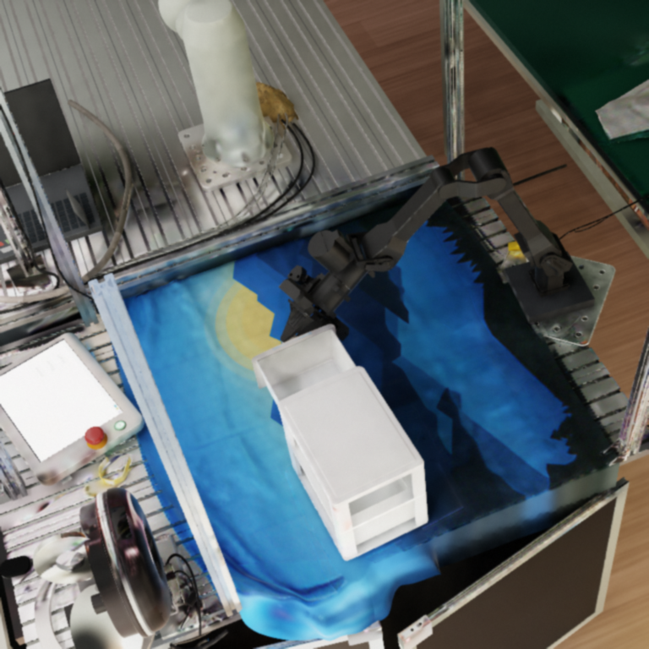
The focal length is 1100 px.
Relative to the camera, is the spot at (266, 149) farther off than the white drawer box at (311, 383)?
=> Yep
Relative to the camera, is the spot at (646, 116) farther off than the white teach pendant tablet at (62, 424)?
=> Yep
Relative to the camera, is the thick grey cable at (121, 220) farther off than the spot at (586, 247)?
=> Nope
